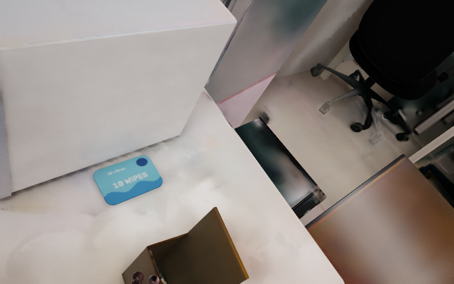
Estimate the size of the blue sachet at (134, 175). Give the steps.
Real span ~ 9.4 cm
Edge pixels: (99, 190), (155, 167)
Apparent span = sqrt((155 - 99)**2 + (190 - 167)**2) = 61 px
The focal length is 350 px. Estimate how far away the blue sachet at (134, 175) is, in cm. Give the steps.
Distance = focal length * real span / apparent span = 350 * 9.4 / 61 = 53.9 cm
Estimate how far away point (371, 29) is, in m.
1.822
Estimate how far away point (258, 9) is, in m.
0.779
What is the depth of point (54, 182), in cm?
49.5
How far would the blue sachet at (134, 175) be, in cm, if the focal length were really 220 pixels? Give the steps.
Distance = focal length * real span / apparent span = 220 * 9.4 / 61 = 33.9 cm
